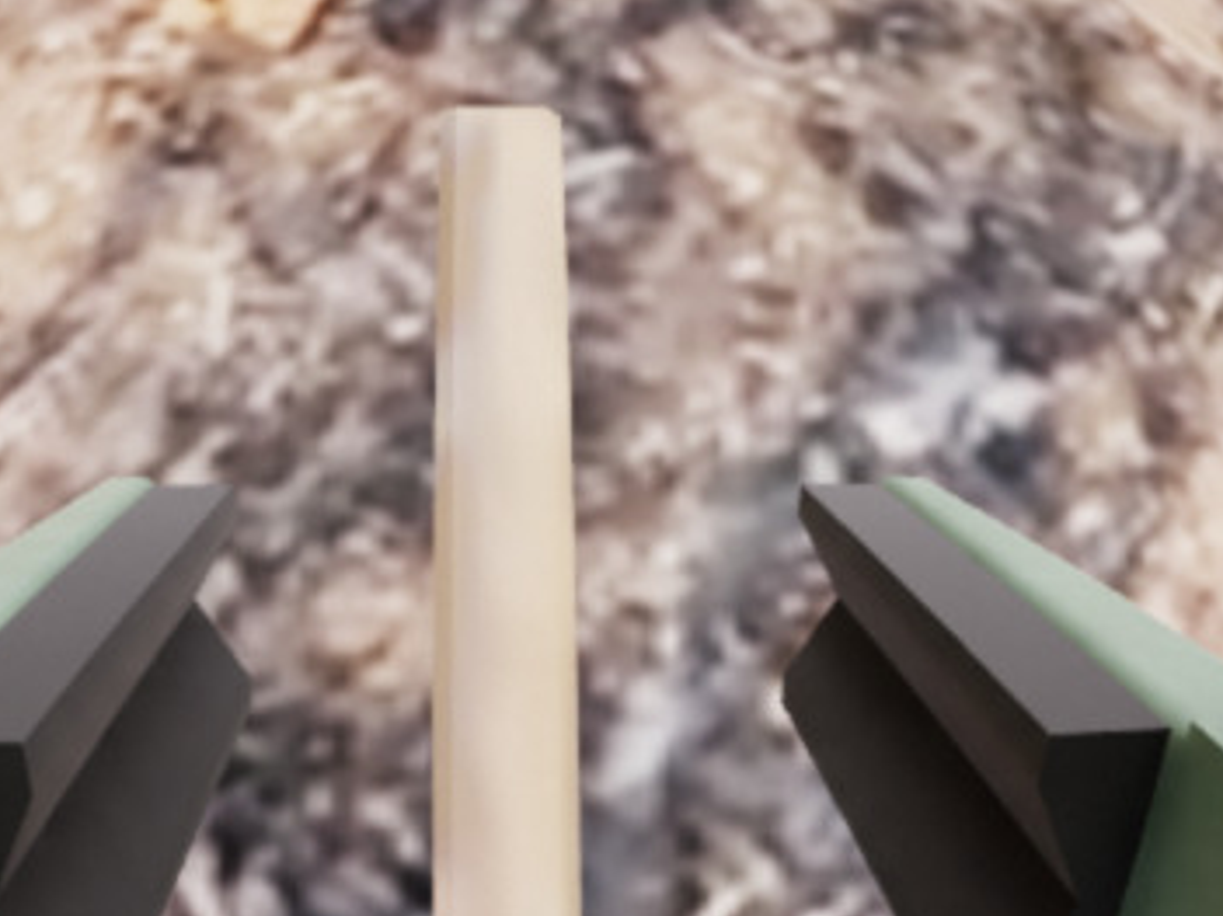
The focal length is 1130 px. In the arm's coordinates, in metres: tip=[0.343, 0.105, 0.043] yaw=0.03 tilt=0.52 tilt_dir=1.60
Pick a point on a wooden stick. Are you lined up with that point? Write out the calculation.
Wooden stick: pixel (493, 203)
Going straight down, the gripper lands at: (515, 609)
Gap right in the image ≈ -0.002 m
Gap up in the image ≈ 0.049 m
Image right, in the arm's axes = (cos(yaw), sin(yaw)) = (cos(0.03), sin(0.03)) = (1.000, 0.030)
Image up, in the arm's axes = (-sin(yaw), cos(yaw)) = (-0.030, 1.000)
Move = gap right · image right + gap up · image up = -0.002 · (1.000, 0.030) + 0.049 · (-0.030, 1.000) = (-0.003, 0.049) m
Goal = tip + move = (0.343, 0.105) + (-0.003, 0.049) = (0.340, 0.154) m
Length of the move = √((-0.003)² + 0.049²) = 0.049 m
Lined up (within 0.02 m)? 0.049 ≥ 0.02, so no
